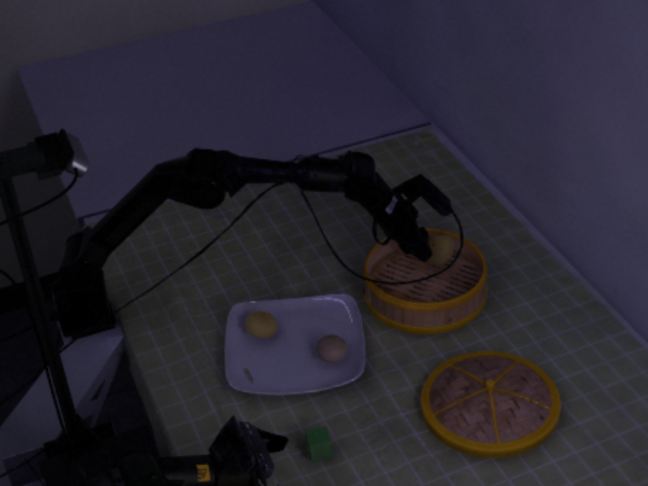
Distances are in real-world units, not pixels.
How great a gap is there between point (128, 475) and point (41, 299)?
12.31 inches

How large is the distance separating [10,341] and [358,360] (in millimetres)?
1562

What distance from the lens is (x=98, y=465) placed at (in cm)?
173.4

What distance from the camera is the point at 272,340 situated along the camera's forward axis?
6.349 feet

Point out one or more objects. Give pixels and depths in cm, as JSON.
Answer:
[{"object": "bamboo steamer lid", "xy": [475, 409], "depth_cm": 173.8}, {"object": "white rectangular plate", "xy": [287, 367], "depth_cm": 188.0}]

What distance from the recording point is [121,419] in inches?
112.67

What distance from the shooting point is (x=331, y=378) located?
1851 millimetres

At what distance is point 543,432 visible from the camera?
5.612 ft

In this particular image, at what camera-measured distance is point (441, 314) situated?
1909 mm

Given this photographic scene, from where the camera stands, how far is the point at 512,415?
172.7 centimetres

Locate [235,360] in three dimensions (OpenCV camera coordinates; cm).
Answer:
(-15.0, 19.8, 189.8)

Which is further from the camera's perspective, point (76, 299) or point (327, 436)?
point (76, 299)

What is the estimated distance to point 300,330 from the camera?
1.951 m

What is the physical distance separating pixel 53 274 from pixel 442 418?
5.820 ft

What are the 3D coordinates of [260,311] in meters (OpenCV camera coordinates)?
(-0.109, 0.119, 1.943)

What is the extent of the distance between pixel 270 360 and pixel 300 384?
3.13 inches

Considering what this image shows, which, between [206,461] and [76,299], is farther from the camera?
[76,299]

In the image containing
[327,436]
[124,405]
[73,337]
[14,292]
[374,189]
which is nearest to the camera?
[327,436]
